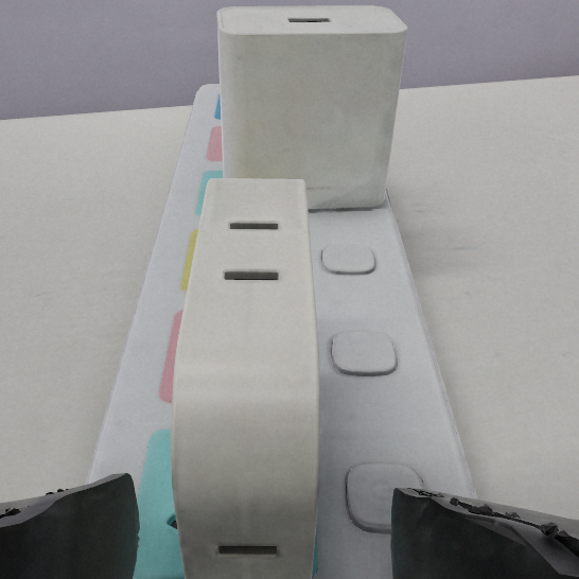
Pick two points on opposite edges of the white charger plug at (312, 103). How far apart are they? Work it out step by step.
Real size ~ 6.2 cm
Endpoints: (312, 6), (312, 208)
Size in the image = 208 - 6 = 202 px
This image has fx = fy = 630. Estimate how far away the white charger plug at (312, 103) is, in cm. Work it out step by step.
Depth = focal length * real size / size in the image = 630 * 6.2 / 202 = 19.3 cm
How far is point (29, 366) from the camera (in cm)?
19.6
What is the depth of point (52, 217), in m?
0.267
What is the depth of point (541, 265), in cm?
24.3
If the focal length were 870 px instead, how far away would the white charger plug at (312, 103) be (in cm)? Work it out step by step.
Depth = focal length * real size / size in the image = 870 * 6.2 / 202 = 26.7 cm
